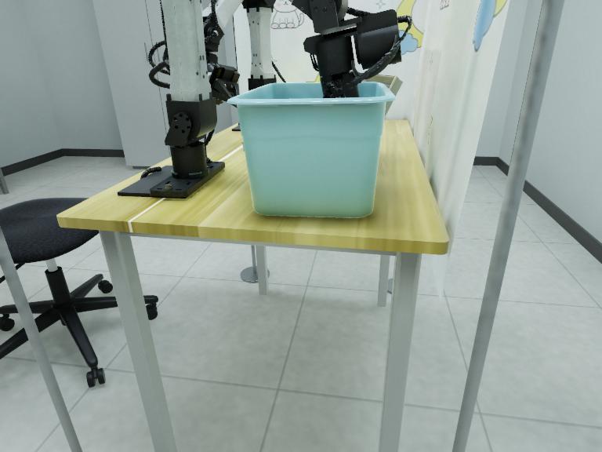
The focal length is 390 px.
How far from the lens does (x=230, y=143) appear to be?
108.1 cm

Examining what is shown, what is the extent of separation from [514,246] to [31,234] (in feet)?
7.03

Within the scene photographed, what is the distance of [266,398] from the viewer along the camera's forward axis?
119.5 centimetres

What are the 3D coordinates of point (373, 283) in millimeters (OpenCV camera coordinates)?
(330, 262, 1771)

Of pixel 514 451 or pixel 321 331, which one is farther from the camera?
pixel 321 331

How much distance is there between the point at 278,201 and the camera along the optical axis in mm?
572

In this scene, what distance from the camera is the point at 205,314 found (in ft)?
5.21

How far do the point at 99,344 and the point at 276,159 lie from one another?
1.25 m

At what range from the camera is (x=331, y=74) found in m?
0.59

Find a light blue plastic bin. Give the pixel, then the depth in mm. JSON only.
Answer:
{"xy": [341, 141], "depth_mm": 518}

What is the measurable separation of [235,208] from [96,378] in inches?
38.29

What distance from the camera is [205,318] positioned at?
1.56 meters

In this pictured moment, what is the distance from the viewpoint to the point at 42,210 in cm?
135.0

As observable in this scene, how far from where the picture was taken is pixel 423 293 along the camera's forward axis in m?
1.69

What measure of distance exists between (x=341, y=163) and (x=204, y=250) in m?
1.69

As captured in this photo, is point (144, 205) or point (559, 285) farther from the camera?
point (559, 285)

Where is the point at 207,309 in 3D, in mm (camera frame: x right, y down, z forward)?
(-389, 347, 1617)

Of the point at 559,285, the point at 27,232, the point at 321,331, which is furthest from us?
the point at 559,285
